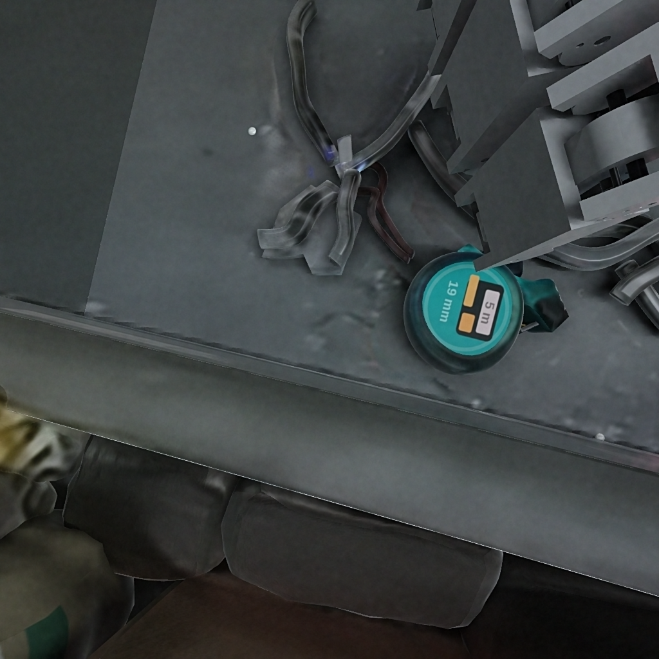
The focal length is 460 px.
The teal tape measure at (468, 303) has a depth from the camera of 235 mm.
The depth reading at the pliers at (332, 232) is 281 mm.
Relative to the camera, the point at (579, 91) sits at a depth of 83 mm.
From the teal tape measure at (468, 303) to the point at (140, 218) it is 222 mm.
